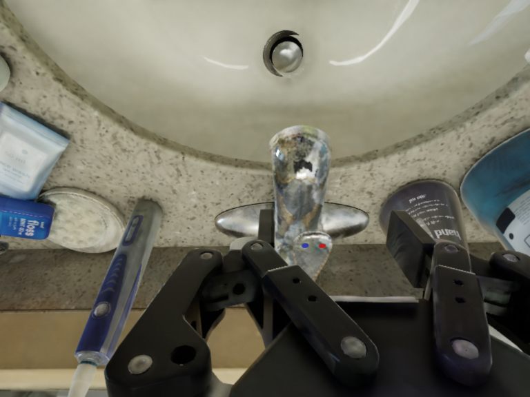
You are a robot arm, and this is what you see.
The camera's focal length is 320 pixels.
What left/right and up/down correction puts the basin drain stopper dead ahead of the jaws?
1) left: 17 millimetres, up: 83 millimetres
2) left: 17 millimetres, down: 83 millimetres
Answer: 1) left: 17 millimetres, up: 83 millimetres
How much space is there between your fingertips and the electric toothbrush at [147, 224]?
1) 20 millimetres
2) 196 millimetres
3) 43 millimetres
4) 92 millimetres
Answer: 2) 196 millimetres
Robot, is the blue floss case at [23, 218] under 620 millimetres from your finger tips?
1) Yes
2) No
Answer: 1) Yes
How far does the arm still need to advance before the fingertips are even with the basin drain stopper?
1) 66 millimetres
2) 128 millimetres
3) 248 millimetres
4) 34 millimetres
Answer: 3) 248 millimetres
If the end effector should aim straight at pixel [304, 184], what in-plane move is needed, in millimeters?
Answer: Left: 9 millimetres, up: 5 millimetres.
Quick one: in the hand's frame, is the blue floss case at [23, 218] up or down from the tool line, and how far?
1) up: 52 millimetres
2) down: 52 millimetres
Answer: 2) down: 52 millimetres
